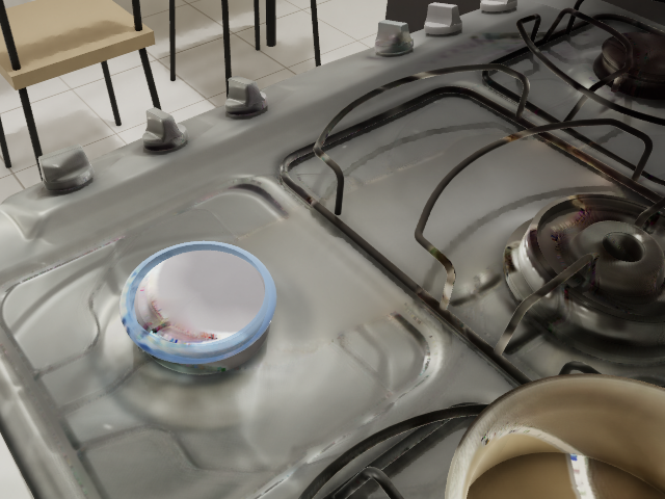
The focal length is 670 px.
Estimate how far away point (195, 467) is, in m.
0.372
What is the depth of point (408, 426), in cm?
33.5
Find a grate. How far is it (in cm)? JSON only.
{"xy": [369, 470], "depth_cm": 32.1}
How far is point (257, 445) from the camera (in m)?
0.381
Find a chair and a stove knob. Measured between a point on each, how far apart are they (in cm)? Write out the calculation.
Chair: pixel (25, 29), depth: about 170.2 cm
Stove knob: pixel (387, 32), depth: about 67.2 cm
Difference in the image plane: about 80.7 cm
Depth difference = 170.2 - 67.2 = 103.0 cm
Straight-line distance = sqrt(difference in the image plane^2 + depth difference^2) = sqrt(80.7^2 + 103.0^2) = 130.8 cm
